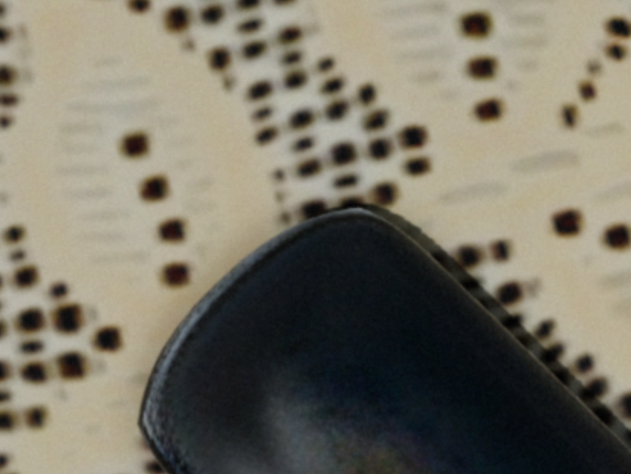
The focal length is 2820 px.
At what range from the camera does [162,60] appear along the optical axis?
0.458 meters

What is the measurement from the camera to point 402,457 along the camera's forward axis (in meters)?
0.430

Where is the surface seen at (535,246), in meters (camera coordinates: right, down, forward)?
(0.035, 0.002, 0.448)

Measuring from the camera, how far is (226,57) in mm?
458

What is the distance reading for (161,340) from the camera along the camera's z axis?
1.472 feet

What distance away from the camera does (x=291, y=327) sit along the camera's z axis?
436 mm

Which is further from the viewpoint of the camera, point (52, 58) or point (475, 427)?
point (52, 58)

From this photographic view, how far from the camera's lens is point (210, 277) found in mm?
450

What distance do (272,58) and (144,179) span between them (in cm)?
2.9

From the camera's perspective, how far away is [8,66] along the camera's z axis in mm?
459

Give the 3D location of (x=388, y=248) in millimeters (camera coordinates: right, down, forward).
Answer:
(11, 2, 441)

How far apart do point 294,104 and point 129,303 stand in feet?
0.136

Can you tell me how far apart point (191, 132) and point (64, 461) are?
0.056 metres

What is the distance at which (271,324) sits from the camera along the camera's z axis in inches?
17.19

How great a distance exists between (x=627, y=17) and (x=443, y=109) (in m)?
0.033

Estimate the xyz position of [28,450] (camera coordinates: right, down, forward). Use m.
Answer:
(-0.045, 0.034, 0.446)

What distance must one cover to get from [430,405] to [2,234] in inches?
2.98

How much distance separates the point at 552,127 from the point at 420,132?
2.1 cm

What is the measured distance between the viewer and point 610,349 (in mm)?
445
